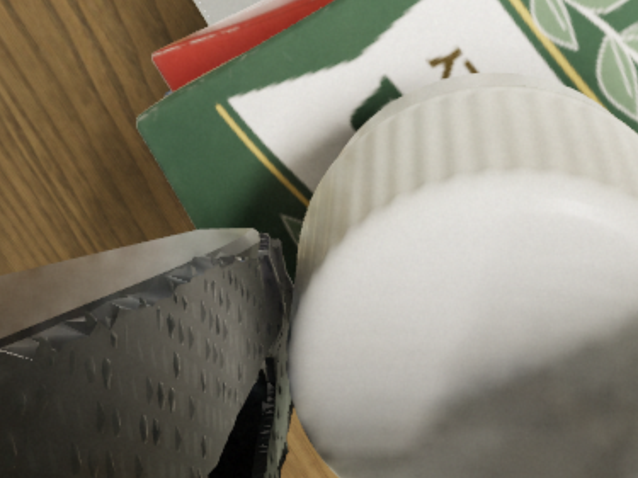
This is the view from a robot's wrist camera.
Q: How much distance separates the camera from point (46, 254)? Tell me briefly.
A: In camera coordinates, point (46, 254) has a depth of 15.3 inches.
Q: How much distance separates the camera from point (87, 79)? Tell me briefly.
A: In camera coordinates, point (87, 79) has a depth of 13.7 inches.
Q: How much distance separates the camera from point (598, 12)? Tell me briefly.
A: In camera coordinates, point (598, 12) has a depth of 3.1 inches.
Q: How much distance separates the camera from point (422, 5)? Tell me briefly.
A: In camera coordinates, point (422, 5) has a depth of 3.3 inches.
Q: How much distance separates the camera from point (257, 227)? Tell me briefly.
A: In camera coordinates, point (257, 227) has a depth of 3.8 inches.
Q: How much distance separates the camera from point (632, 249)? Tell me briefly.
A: In camera coordinates, point (632, 249) has a depth of 2.0 inches.
